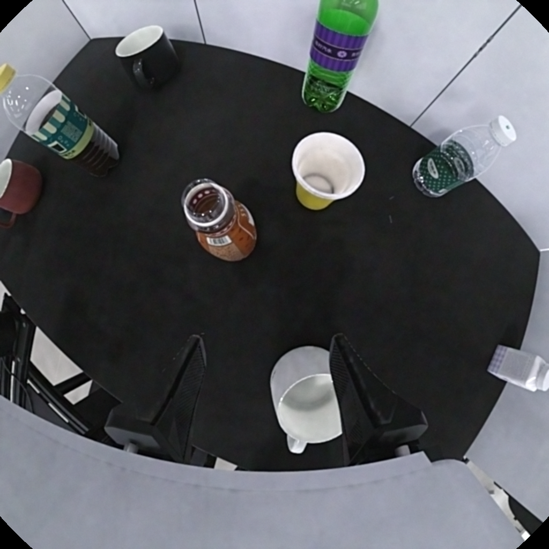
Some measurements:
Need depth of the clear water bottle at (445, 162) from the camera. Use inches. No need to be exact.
9 inches
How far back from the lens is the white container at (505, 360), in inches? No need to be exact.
11 inches
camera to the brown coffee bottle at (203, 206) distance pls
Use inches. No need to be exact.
8 inches
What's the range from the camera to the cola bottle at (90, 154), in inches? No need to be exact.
10 inches
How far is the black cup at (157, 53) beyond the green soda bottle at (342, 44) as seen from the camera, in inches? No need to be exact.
3 inches
